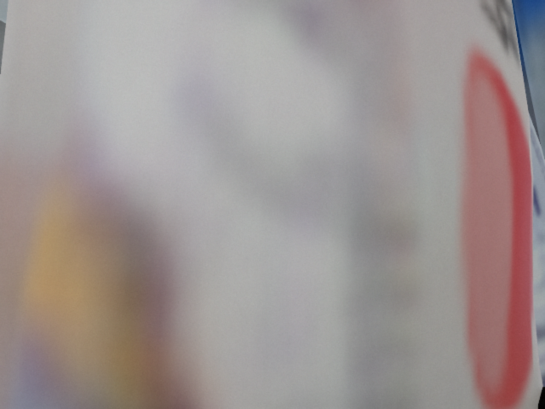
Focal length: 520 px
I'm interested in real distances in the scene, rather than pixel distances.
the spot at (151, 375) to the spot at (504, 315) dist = 5.1 centimeters
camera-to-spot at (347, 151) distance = 6.1 centimeters
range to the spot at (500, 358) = 7.5 centimeters
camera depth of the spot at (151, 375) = 5.6 centimeters
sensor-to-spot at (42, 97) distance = 6.2 centimeters
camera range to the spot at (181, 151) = 5.6 centimeters
